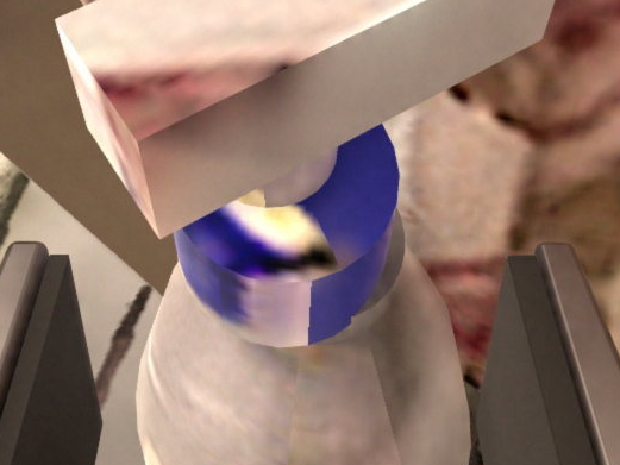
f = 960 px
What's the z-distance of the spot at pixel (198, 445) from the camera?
Depth: 15.6 cm.
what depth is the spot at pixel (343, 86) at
About 9.5 cm.
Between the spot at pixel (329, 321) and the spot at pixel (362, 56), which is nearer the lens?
Should be the spot at pixel (362, 56).
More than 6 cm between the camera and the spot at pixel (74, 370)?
Yes
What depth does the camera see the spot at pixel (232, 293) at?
Roughly 11.8 cm.
